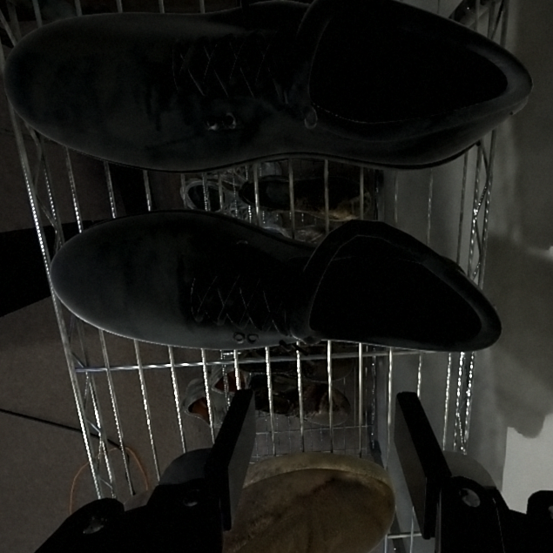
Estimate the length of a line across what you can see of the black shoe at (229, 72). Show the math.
True size ≈ 24.4 cm
Opposite edges: (75, 16), (460, 156)
Size in the image = √((460 − 75)² + (156 − 16)²) = 410 px
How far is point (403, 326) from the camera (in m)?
0.25
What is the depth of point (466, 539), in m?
0.06
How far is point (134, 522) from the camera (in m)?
0.07
